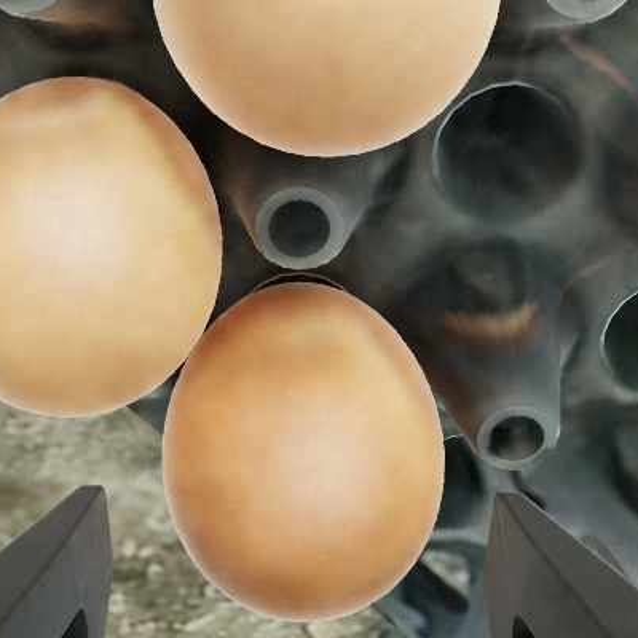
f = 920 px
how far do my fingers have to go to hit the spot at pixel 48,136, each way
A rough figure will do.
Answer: left: 3 cm, up: 5 cm and forward: 1 cm
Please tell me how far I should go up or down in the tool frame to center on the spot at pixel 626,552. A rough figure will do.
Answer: down: 3 cm
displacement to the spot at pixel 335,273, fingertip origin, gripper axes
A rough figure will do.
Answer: right: 1 cm, up: 1 cm and forward: 5 cm
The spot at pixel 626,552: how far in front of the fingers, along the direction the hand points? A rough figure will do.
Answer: 3 cm
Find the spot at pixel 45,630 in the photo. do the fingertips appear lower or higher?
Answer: higher
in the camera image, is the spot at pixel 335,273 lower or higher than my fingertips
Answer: higher
